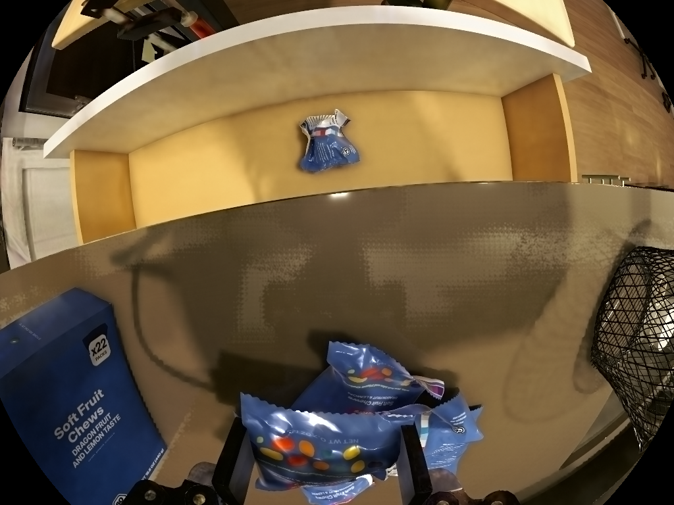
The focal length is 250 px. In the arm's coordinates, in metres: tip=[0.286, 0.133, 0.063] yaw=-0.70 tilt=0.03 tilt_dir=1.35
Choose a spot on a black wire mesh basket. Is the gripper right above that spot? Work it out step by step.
Black wire mesh basket: at (609, 295)
Spot straight below the gripper: (327, 390)
Gap right in the picture ~ 0.210 m
Gap up in the picture ~ 0.041 m
Picture right, in the arm's axes = (cos(yaw), sin(yaw)) = (cos(-0.70), sin(-0.70)) = (0.765, -0.644)
Picture up, in the arm's axes = (-sin(yaw), cos(yaw)) = (0.644, 0.765)
Move = gap right * picture right + gap up * picture up = 0.210 * (0.765, -0.644) + 0.041 * (0.644, 0.765) = (0.187, -0.104) m
Target = tip + move = (0.286, 0.133) + (0.187, -0.104) = (0.473, 0.029) m
Length of the move = sqrt(0.187**2 + (-0.104)**2) = 0.214 m
Lined up (within 0.02 m)? 0.214 >= 0.02, so no
